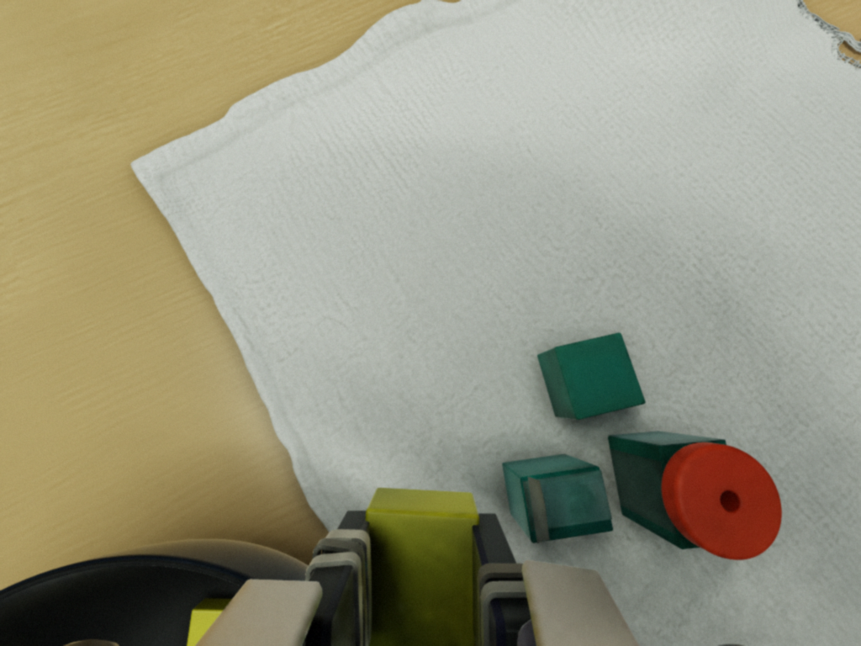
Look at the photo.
Is the breadth of the teal-green block at pixel (555, 484) smaller than 7 centimetres? Yes or no?
yes

Grasp planning: width of the plain green block at pixel (604, 367)? Answer in a sentence.
Side to side, the width of the plain green block at pixel (604, 367) is about 3.8 centimetres.

Camera-to-teal-green block at pixel (555, 484) range? Answer in a sentence.
The camera is separated from the teal-green block at pixel (555, 484) by 13.0 centimetres.

Measure the straight-line distance from the teal-green block at pixel (555, 484) to the plain green block at pixel (604, 367). Reply in plain English.
Straight-line distance, the teal-green block at pixel (555, 484) to the plain green block at pixel (604, 367): 5.3 centimetres.

